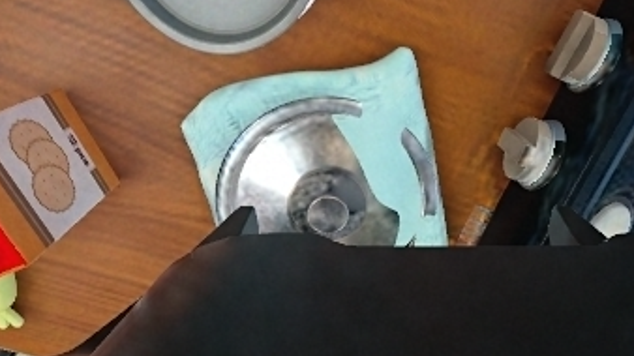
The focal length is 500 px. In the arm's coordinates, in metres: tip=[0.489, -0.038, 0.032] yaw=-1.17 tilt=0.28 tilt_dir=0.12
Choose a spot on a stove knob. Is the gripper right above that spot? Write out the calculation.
Stove knob: pixel (522, 154)
Spot straight below the gripper: (383, 139)
Offset right in the image ≈ 0.057 m
Offset up in the image ≈ -0.004 m
Image right, in the arm's axes = (cos(yaw), sin(yaw)) = (cos(-1.17), sin(-1.17)) = (0.390, -0.921)
Image up, in the arm's axes = (-sin(yaw), cos(yaw)) = (0.921, 0.390)
Move = offset right × image right + offset up × image up = 0.057 × (0.390, -0.921) + (-0.004) × (0.921, 0.390) = (0.019, -0.054) m
Goal = tip + move = (0.489, -0.038) + (0.019, -0.054) = (0.508, -0.092) m
Distance to move = √(0.019² + (-0.054)²) = 0.057 m
Lined up (within 0.02 m)? 0.057 ≥ 0.02, so no
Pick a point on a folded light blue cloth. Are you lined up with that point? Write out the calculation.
Folded light blue cloth: pixel (381, 115)
Spot straight below the gripper: (383, 139)
Offset right in the image ≈ -0.001 m
Offset up in the image ≈ 0.011 m
Image right, in the arm's axes = (cos(yaw), sin(yaw)) = (cos(-1.17), sin(-1.17)) = (0.390, -0.921)
Image up, in the arm's axes = (-sin(yaw), cos(yaw)) = (0.921, 0.390)
Move = offset right × image right + offset up × image up = -0.001 × (0.390, -0.921) + 0.011 × (0.921, 0.390) = (0.010, 0.005) m
Goal = tip + move = (0.489, -0.038) + (0.010, 0.005) = (0.499, -0.033) m
Distance to move = √(0.010² + 0.005²) = 0.011 m
Lined up (within 0.02 m)? 0.011 < 0.02, so yes
